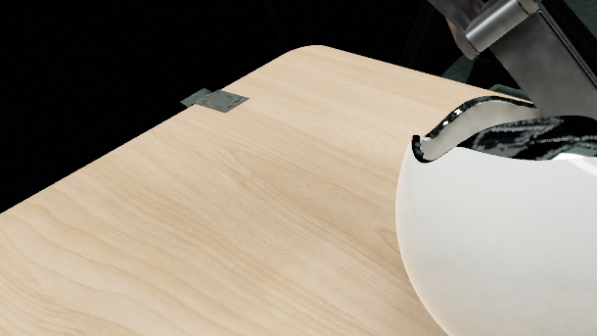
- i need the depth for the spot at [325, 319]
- 324 mm.
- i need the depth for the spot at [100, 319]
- 368 mm.
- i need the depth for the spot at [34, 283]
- 409 mm.
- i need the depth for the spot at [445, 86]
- 471 mm.
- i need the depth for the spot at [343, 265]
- 351 mm.
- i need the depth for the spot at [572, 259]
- 196 mm.
